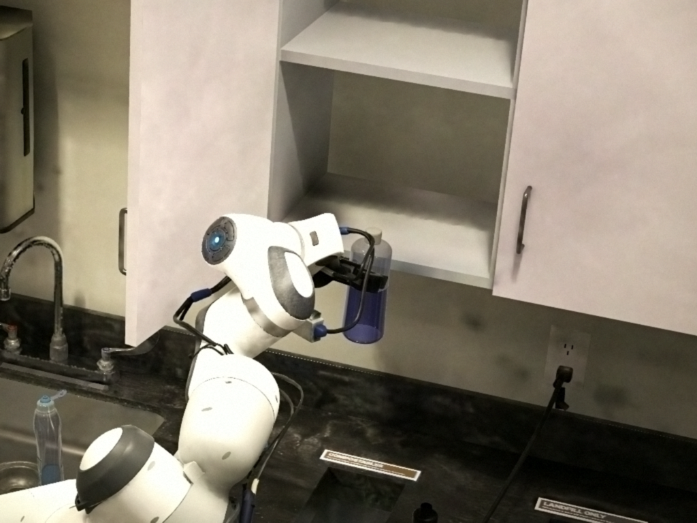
> Measure the straight-line distance from the bottle at x=45, y=420 to the sink faucet at x=34, y=243.
A) 11.3 feet
B) 1.1 feet
C) 5.2 feet
D) 2.4 feet
B
> Measure the straight-line distance from point x=496, y=494 to point x=107, y=365.
A) 2.6 feet
B) 0.9 feet
C) 1.6 feet
A
> Measure the straight-line distance from point x=273, y=53 to point x=528, y=215.
A) 0.5 feet
B) 2.6 feet
C) 1.5 feet
D) 0.9 feet
C
> Measure the straight-line distance from point x=175, y=519 to point x=219, y=329.
A) 1.3 feet
B) 2.1 feet
C) 3.5 feet
A
> Is point x=219, y=329 nearer the camera than the bottle at x=45, y=420, or is it the reverse?
A) the bottle at x=45, y=420
B) point x=219, y=329
B
> Which is the closer of the two, the sink faucet at x=34, y=243 or point x=185, y=262?
A) the sink faucet at x=34, y=243
B) point x=185, y=262
B
> Now determine: point x=528, y=215 or point x=107, y=365, which is farther from the camera?
A) point x=107, y=365
B) point x=528, y=215
A
> Quick one: point x=273, y=53 or point x=175, y=519, which is farther out from the camera?
A) point x=175, y=519
B) point x=273, y=53
B
